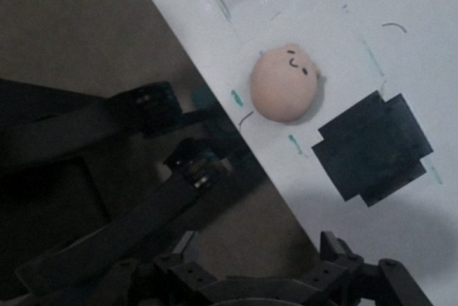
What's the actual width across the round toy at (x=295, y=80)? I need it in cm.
Width-wise, the round toy at (x=295, y=80) comes in at 8.5 cm.
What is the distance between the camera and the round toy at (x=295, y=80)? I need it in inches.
From the lens, the round toy at (x=295, y=80) is about 13.2 in away.
